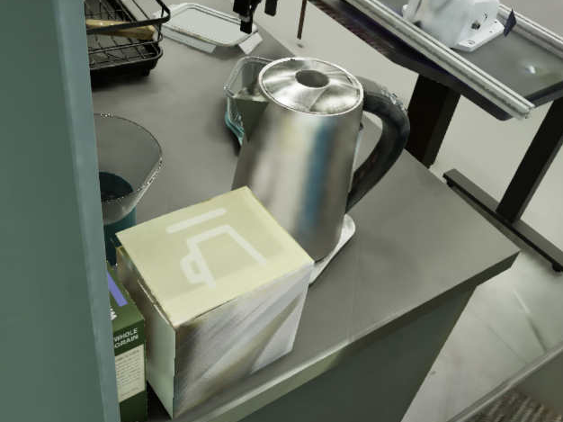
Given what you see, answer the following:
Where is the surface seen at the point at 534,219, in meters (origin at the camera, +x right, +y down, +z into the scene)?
(0.941, 0.033, 2.286)

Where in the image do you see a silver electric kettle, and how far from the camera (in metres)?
(289,126), 0.641 metres

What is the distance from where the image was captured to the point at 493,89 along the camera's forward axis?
1052 millimetres

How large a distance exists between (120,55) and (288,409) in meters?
0.661

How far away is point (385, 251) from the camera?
83.6 centimetres

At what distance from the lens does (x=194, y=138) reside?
37.66 inches

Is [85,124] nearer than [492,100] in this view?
Yes

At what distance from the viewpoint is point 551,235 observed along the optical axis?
7.339ft

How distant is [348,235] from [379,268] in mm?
61

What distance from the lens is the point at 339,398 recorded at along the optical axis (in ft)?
2.899

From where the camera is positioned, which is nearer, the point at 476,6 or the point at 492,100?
the point at 492,100

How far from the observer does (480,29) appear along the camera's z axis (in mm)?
1228

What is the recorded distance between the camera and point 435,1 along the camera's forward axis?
3.763 ft

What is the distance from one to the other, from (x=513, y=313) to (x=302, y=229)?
143.5cm

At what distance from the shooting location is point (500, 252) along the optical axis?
0.866 metres

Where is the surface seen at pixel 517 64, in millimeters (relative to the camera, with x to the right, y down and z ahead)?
(451, -280, 1176)

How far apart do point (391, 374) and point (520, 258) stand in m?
1.338

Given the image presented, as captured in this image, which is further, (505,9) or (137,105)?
(505,9)
